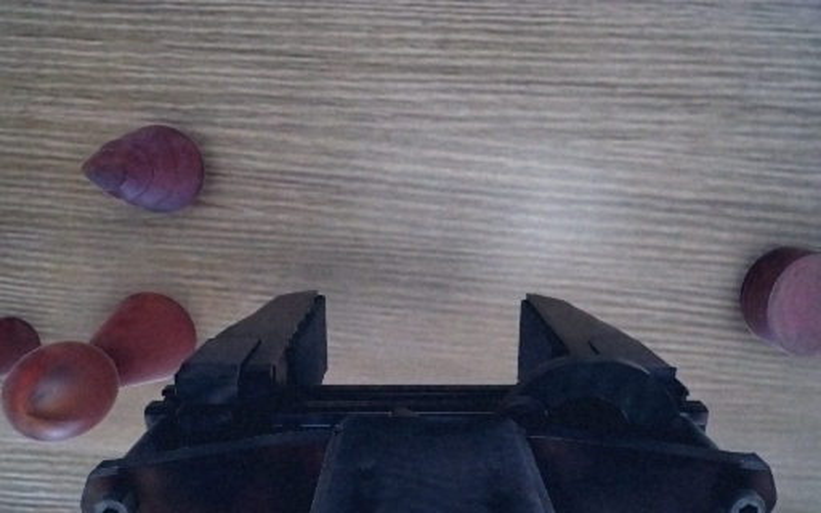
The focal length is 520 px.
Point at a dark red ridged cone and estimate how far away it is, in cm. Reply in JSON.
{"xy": [148, 159], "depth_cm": 18.3}
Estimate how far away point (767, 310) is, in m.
0.198
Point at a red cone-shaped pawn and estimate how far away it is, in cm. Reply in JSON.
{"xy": [154, 347], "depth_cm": 20.3}
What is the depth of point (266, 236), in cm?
21.8
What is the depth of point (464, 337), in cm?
22.2
